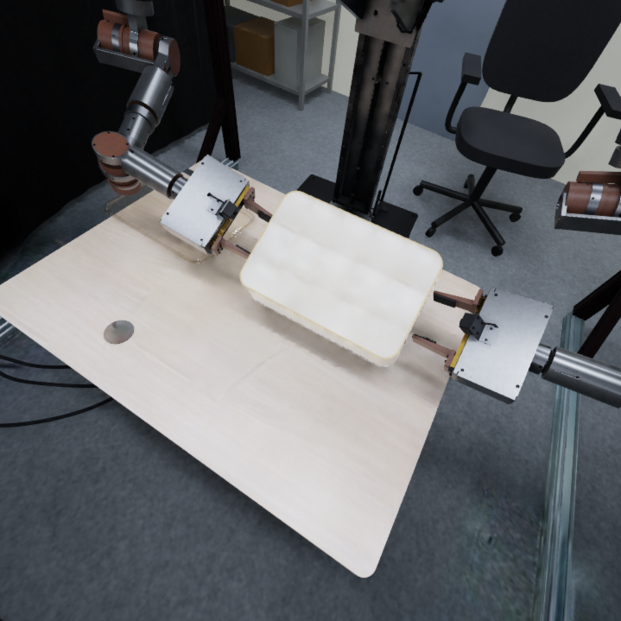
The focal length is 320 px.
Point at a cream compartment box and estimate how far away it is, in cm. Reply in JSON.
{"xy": [322, 242], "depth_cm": 51.6}
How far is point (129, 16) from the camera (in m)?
0.627
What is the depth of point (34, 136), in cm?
133.2
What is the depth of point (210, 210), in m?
0.541
